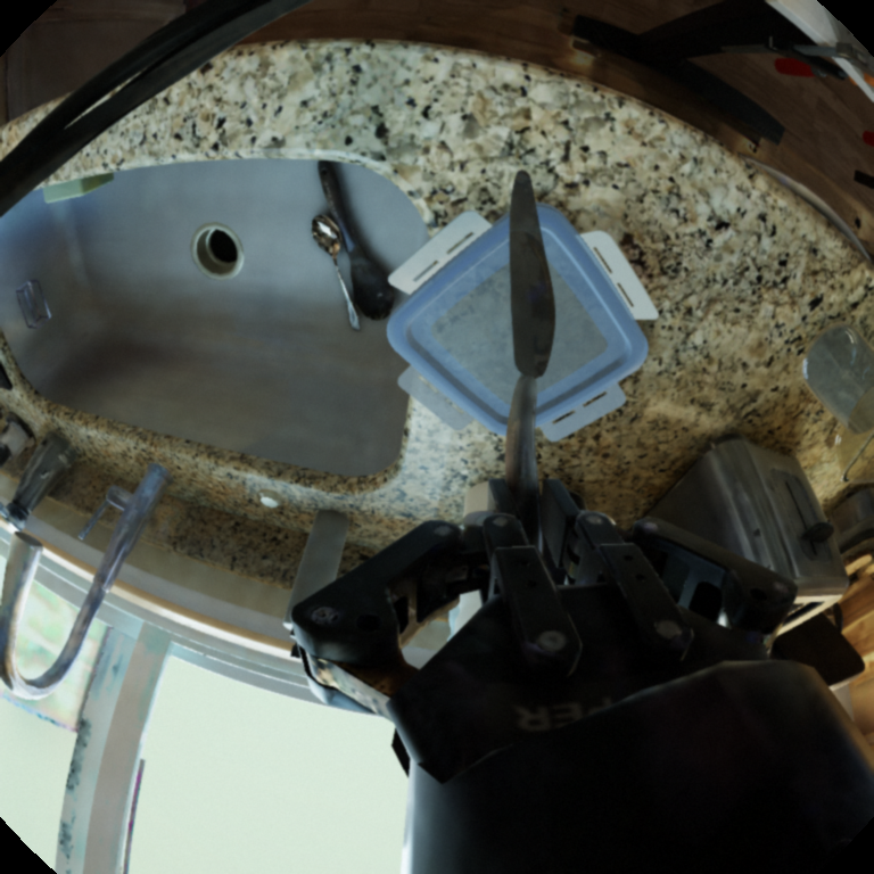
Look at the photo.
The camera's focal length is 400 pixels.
[request] move needed by the fingertips to reach the clear drinking glass @ (830, 355), gripper frame
(in meters)
[reply] right by 0.317, up by 0.080, forward by 0.098
